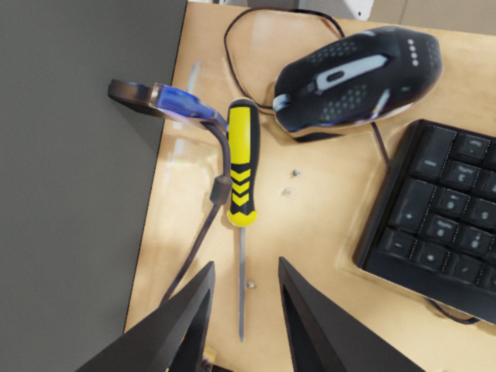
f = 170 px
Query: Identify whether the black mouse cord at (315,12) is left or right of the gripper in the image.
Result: To grasp the black mouse cord at (315,12), the jaws have to slide right.
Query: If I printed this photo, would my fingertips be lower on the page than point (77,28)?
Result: Yes.
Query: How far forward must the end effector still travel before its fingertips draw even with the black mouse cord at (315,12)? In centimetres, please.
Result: To be level with the black mouse cord at (315,12), the gripper must still advance 10.3 centimetres.
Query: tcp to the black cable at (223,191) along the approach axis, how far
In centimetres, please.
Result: The axial distance from the jaws to the black cable at (223,191) is 2.9 centimetres.
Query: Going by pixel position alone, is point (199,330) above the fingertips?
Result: No.
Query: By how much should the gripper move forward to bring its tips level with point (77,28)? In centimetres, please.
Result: For the fingertips to be even with point (77,28), the arm must advance 3.2 centimetres.
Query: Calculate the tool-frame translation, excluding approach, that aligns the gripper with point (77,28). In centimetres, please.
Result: To line the gripper up with point (77,28) in its own frame, it should move 9.3 centimetres to the left and 13.5 centimetres up.
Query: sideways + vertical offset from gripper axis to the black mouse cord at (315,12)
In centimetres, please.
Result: The sideways and vertical offset from the gripper's axis to the black mouse cord at (315,12) is 5.9 centimetres to the right and 17.7 centimetres up.
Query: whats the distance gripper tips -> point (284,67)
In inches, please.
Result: The Euclidean distance from the gripper fingertips to point (284,67) is 6.0 inches.
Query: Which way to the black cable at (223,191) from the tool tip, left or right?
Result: Relative to the end effector, the black cable at (223,191) falls on the left.
